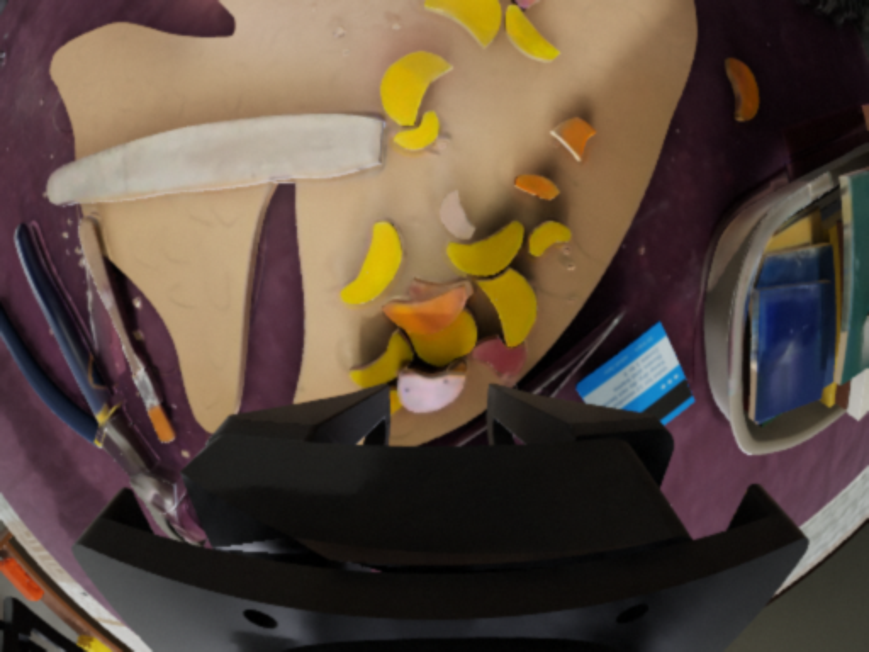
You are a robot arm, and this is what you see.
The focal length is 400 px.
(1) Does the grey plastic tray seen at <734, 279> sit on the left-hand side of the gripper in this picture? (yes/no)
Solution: No.
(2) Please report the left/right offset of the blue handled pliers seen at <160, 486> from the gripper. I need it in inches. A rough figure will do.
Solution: Left 6 inches.
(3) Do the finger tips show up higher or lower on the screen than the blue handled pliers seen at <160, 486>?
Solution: The finger tips are higher in the picture.
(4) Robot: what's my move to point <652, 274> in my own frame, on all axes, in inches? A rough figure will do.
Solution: Right 4 inches, up 2 inches, forward 1 inch.
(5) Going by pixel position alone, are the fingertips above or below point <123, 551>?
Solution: In the picture, the fingertips are above point <123, 551>.
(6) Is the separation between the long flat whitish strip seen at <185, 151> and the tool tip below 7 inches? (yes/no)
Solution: Yes.
